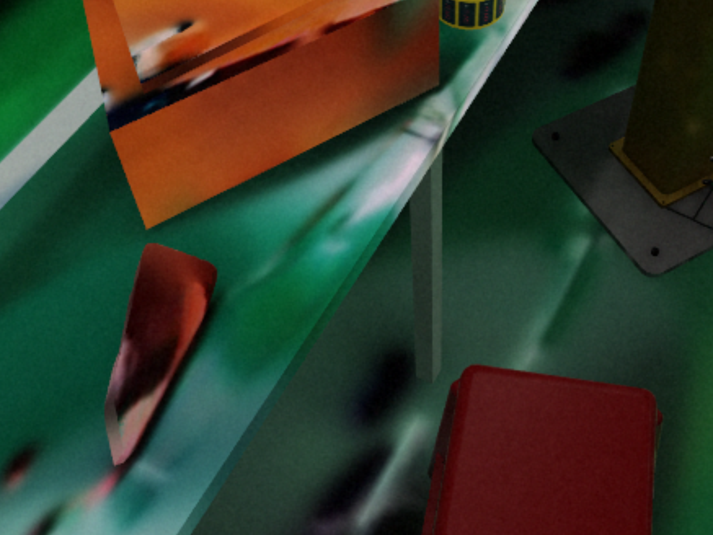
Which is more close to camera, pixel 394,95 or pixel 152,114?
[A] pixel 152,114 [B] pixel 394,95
[A]

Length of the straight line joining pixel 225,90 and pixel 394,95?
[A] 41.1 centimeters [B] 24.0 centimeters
[B]

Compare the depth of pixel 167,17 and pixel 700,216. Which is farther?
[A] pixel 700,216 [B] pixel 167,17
[A]

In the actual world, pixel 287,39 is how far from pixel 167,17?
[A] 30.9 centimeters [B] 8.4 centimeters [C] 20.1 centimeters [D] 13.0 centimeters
[D]

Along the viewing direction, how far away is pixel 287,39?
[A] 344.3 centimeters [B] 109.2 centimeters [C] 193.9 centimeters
[B]

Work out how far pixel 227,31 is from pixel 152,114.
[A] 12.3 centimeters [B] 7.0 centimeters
[A]

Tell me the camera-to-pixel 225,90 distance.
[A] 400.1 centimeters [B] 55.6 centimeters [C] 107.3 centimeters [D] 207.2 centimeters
[C]

